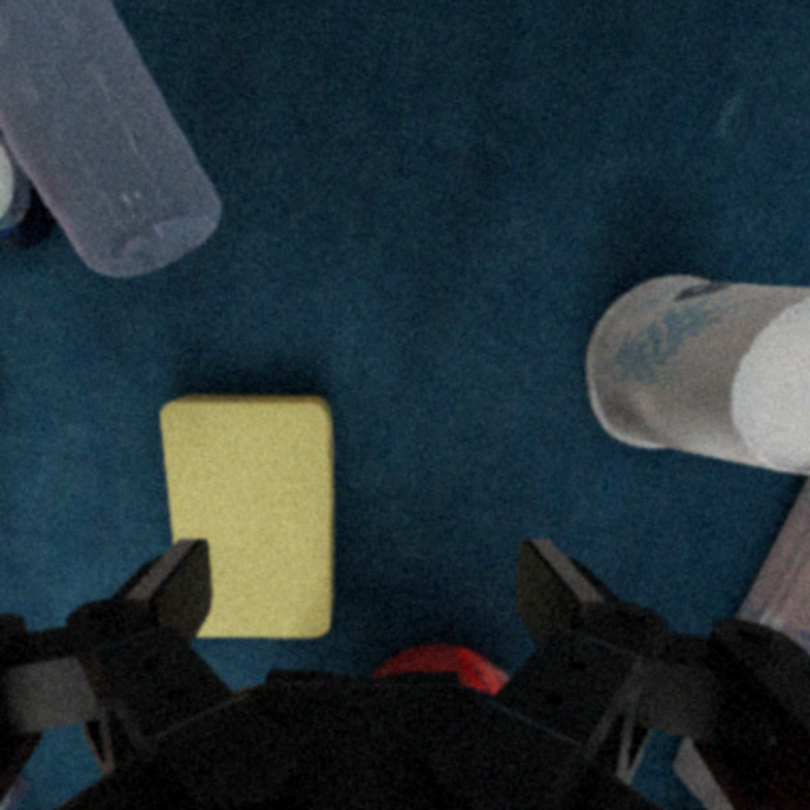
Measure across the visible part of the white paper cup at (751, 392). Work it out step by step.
Real size: about 5.7 cm
Edge pixels: (746, 464), (761, 285)
Size in the image = sqrt((761 - 746)^2 + (464 - 285)^2) = 180 px
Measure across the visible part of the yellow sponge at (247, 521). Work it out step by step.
Real size: about 11.2 cm
Edge pixels: (247, 394), (247, 637)
Size in the image = 637 - 394 = 243 px
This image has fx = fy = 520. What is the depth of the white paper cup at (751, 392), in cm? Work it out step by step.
Distance = focal length * real size / size in the image = 520 * 5.7 / 180 = 16.5 cm
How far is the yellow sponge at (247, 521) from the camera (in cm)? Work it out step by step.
Distance = focal length * real size / size in the image = 520 * 11.2 / 243 = 24.0 cm
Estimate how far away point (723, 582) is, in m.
0.260
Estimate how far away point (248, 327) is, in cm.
23.5
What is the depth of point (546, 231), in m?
0.222
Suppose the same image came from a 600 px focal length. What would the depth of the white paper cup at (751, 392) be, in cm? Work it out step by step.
Distance = focal length * real size / size in the image = 600 * 5.7 / 180 = 19.0 cm
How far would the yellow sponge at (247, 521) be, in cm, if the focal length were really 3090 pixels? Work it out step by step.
Distance = focal length * real size / size in the image = 3090 * 11.2 / 243 = 142.4 cm
